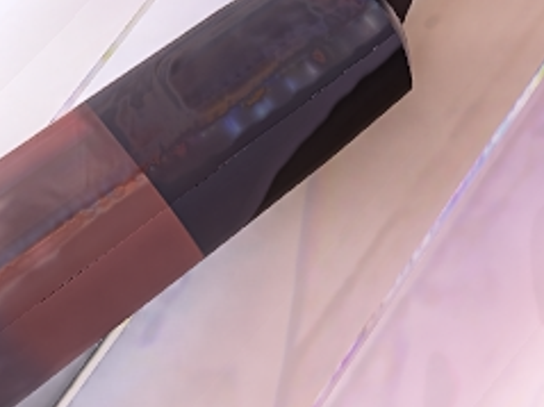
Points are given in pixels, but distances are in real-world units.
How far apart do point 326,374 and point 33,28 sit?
19.4 centimetres

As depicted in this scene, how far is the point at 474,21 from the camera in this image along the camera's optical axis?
1.318 ft

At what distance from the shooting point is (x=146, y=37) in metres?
0.45

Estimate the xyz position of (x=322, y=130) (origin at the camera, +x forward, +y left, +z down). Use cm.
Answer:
(36.4, -1.5, -2.2)

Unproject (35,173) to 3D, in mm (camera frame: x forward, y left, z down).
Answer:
(354, 68, -8)

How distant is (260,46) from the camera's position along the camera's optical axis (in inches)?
14.13

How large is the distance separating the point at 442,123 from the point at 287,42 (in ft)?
0.20

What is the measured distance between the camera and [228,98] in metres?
0.35

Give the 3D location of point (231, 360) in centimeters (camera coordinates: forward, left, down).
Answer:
(37.3, 1.3, 4.9)

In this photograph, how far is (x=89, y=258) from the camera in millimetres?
345

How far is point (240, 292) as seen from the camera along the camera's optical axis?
0.38 metres

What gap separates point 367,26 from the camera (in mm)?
359

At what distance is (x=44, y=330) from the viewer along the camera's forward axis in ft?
1.15

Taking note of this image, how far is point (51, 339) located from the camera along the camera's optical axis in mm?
353
